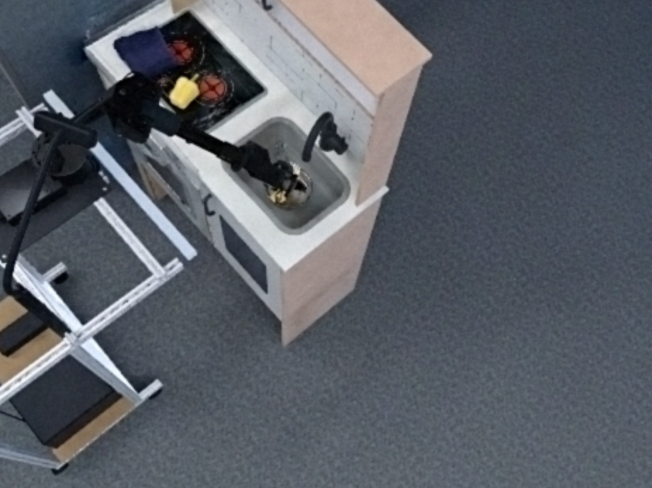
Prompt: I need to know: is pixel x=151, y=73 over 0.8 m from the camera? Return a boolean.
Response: true

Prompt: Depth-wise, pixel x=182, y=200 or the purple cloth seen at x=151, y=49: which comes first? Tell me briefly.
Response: The purple cloth seen at x=151, y=49 is in front.

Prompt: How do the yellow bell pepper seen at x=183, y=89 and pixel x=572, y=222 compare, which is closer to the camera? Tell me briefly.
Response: Pretty sure it's the yellow bell pepper seen at x=183, y=89.

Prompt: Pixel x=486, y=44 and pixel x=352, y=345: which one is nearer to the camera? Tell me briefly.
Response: Pixel x=352, y=345 sits closer.

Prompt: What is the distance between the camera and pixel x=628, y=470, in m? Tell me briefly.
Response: Approximately 1.87 m.

